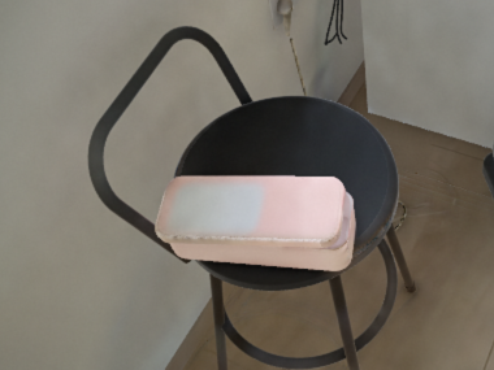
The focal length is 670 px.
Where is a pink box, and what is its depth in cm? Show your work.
Pixel: (299, 222)
Edges: (160, 209), (356, 225)
Size in the image = sqrt((356 - 160)**2 + (225 - 209)**2) = 197 px
Physical size ~ 22.0 cm
Depth = focal length * physical size / size in the image = 670 * 22.0 / 197 = 74.8 cm
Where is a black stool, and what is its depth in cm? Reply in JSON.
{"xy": [298, 123], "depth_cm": 90.0}
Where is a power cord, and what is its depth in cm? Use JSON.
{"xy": [285, 5], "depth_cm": 114.7}
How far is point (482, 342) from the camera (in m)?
1.210
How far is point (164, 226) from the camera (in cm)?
74.3
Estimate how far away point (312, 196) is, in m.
0.721
